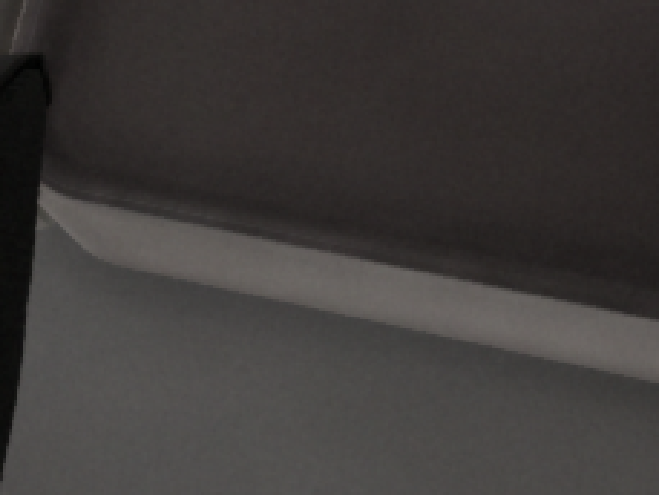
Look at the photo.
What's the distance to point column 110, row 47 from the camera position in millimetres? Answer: ~167 mm
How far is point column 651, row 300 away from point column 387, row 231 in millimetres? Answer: ~36 mm
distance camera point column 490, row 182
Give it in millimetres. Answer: ~165 mm
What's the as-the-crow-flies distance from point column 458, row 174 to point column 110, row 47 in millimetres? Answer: ~55 mm
